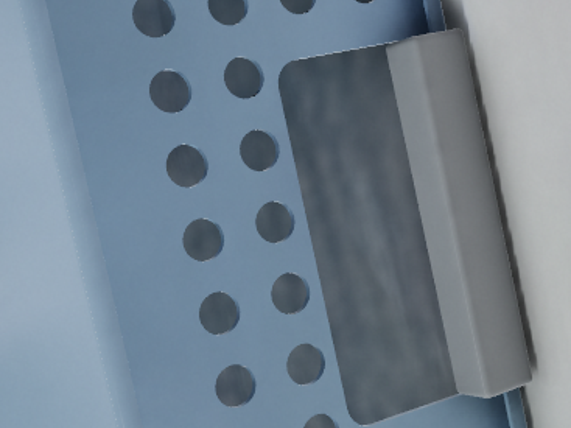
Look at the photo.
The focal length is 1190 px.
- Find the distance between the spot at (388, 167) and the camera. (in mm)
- ~286 mm
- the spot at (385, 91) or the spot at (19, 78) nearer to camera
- the spot at (19, 78)
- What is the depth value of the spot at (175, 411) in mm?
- ~230 mm
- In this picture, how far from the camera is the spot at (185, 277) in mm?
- ~232 mm
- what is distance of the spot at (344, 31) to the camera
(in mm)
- ~247 mm
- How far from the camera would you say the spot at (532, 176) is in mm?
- ~239 mm
